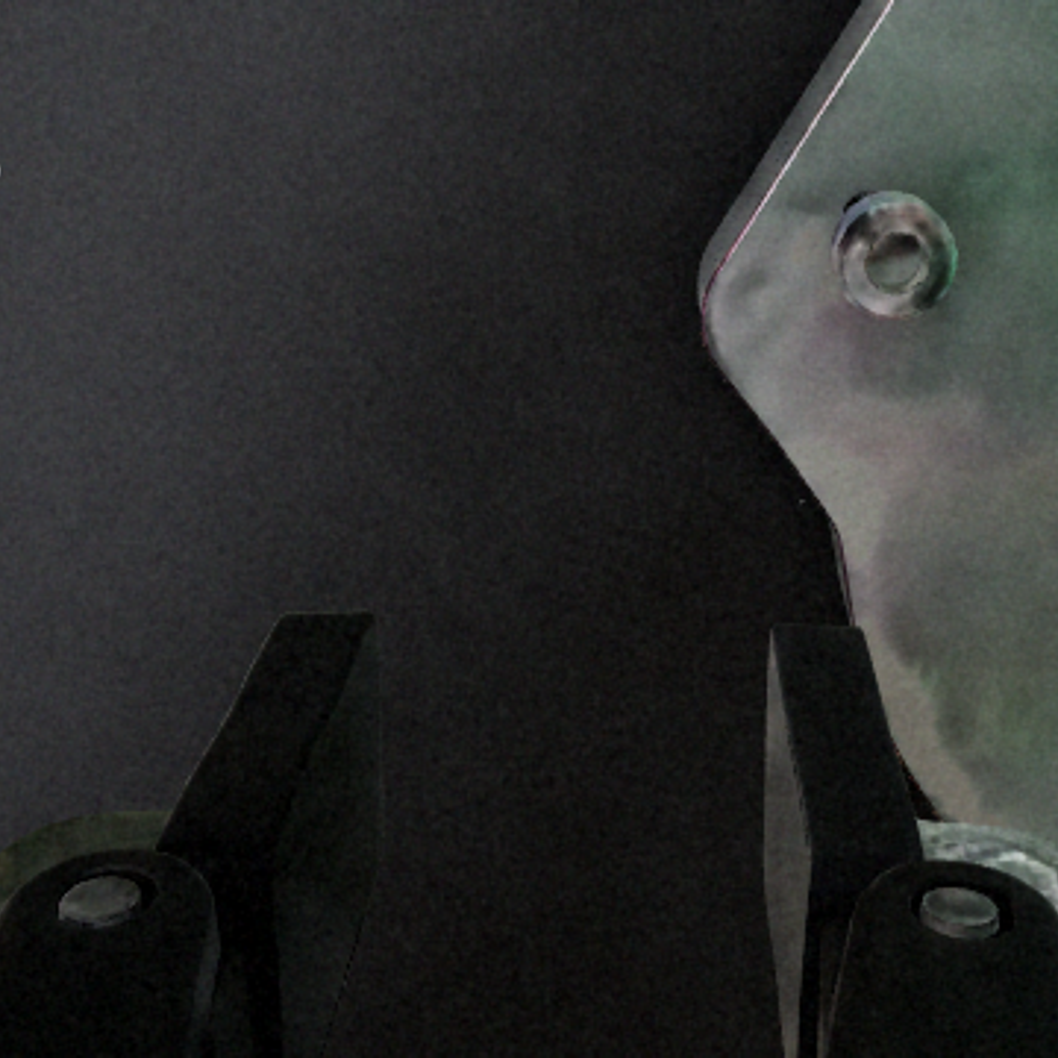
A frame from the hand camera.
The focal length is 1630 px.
Operator: Along the viewing direction, how far away is the bolt @ (900,251)?
Robot: Approximately 18 cm.
